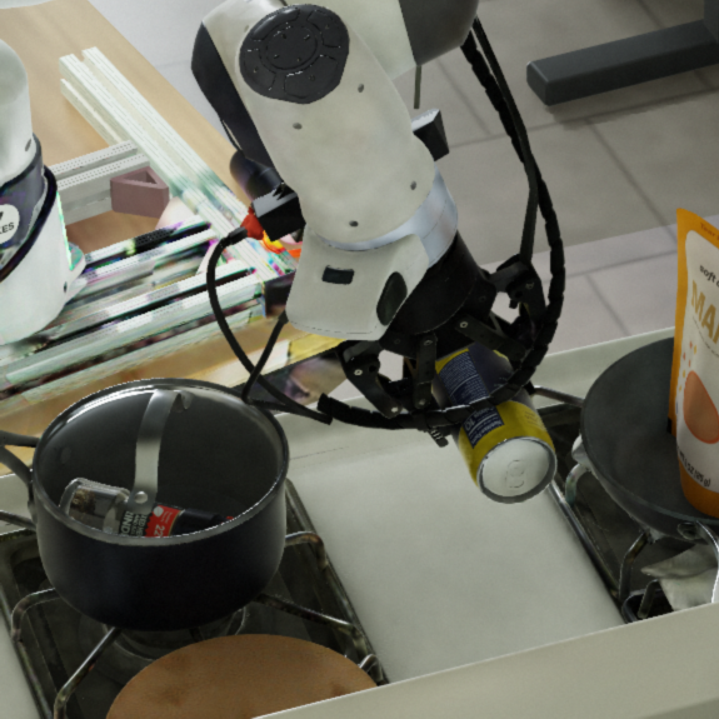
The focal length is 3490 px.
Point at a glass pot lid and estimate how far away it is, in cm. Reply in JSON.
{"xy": [150, 432], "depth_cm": 224.6}
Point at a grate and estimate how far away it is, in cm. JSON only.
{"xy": [306, 537], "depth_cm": 235.9}
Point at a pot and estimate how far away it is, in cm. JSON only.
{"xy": [219, 574], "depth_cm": 225.2}
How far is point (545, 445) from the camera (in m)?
2.26
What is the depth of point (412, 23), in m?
2.15
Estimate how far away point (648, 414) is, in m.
2.45
